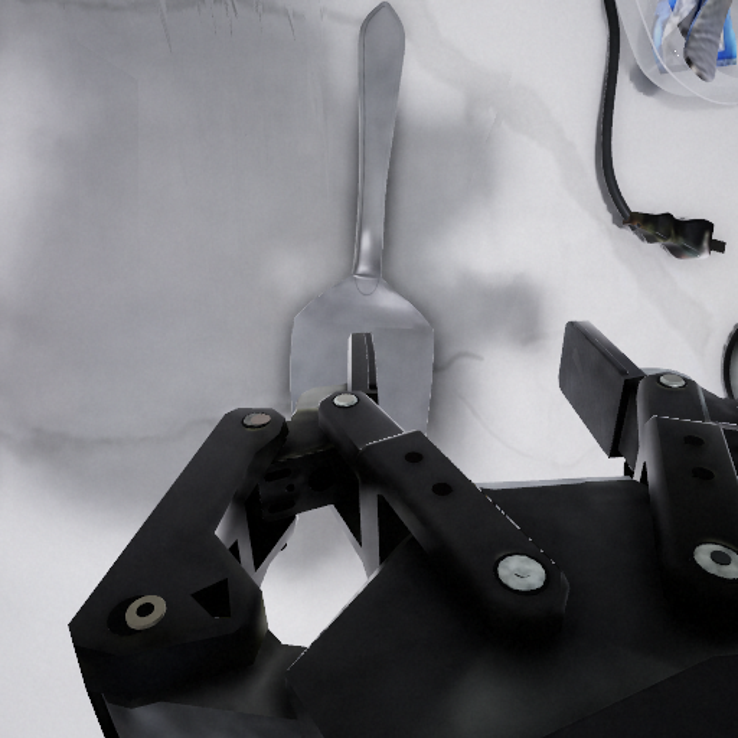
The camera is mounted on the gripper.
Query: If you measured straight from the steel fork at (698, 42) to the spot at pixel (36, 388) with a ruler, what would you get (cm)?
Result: 33.5
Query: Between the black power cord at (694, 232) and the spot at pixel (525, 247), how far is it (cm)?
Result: 8.5
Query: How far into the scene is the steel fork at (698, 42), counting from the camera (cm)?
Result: 26.1
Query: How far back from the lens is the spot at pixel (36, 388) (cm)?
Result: 26.6
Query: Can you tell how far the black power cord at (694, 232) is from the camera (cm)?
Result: 29.8
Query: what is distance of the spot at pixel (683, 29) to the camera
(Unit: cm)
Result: 29.0
